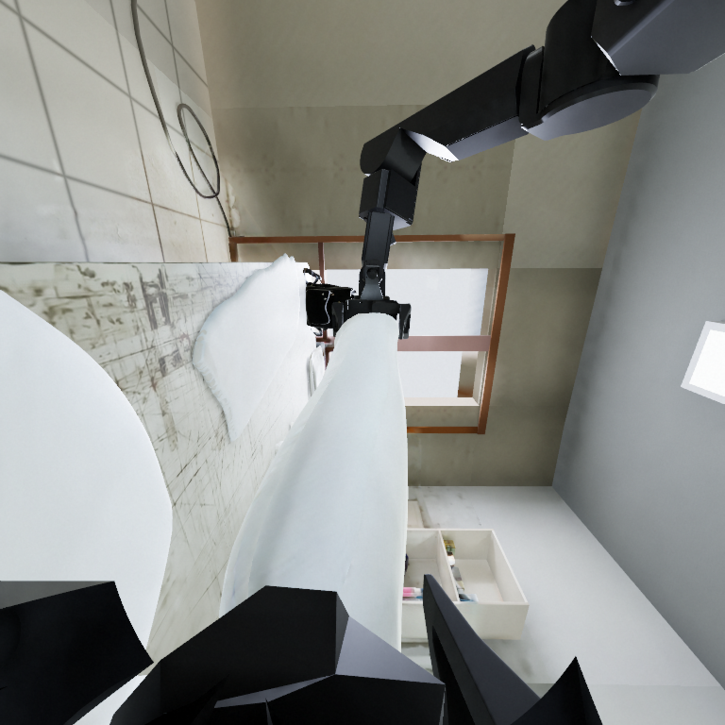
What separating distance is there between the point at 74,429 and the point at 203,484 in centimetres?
40.1

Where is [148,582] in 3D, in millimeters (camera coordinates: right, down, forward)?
(-189, 195, 254)

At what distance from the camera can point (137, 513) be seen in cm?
25.3

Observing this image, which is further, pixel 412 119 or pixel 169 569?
pixel 412 119

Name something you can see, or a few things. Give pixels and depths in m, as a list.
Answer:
- white sheet (245, 337): 0.708 m

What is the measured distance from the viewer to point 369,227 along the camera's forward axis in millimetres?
596

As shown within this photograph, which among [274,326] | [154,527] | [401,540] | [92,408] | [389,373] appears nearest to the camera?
[401,540]

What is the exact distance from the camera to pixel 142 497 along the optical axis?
26.3 centimetres

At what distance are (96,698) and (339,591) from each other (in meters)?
0.088

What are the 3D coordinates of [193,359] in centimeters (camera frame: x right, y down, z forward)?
(-29.9, -0.6, 50.8)

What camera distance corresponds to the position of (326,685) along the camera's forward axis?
1.3 cm

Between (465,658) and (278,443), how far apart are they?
3.253 ft

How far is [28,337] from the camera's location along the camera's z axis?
0.587 feet

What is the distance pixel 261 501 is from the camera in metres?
0.097

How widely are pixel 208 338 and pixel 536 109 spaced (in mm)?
617

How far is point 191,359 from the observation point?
1.663ft

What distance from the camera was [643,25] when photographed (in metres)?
0.242

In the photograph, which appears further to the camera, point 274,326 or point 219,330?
point 274,326
